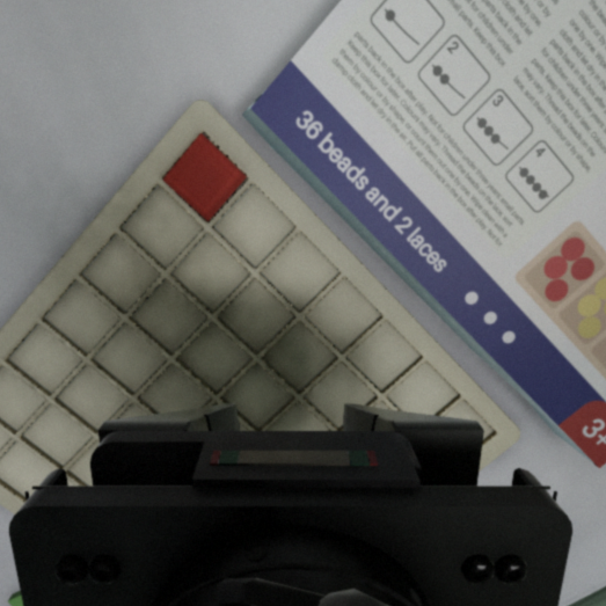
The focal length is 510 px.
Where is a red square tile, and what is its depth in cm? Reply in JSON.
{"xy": [196, 172], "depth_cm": 21.1}
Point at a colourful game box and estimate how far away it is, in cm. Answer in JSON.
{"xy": [554, 173], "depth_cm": 18.9}
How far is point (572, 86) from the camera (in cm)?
18.0
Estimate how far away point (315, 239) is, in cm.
22.3
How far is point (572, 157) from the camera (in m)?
0.187
